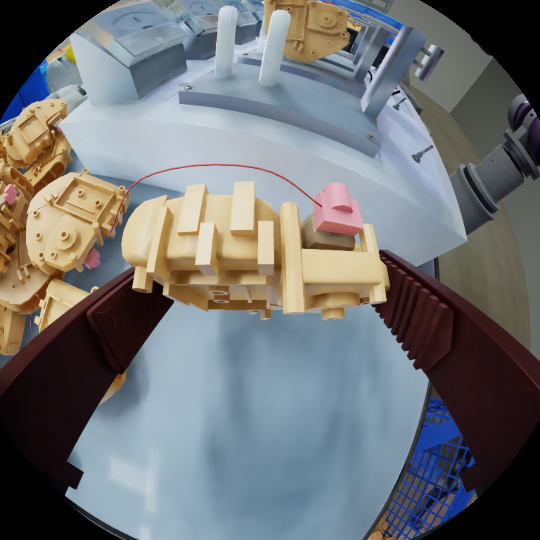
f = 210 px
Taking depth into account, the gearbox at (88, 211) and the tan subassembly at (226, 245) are 130 mm apart.
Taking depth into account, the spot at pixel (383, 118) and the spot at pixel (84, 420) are 238 mm apart.
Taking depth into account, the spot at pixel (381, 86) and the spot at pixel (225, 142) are 102 mm apart.
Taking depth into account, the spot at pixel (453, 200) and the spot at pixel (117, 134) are 243 mm apart.
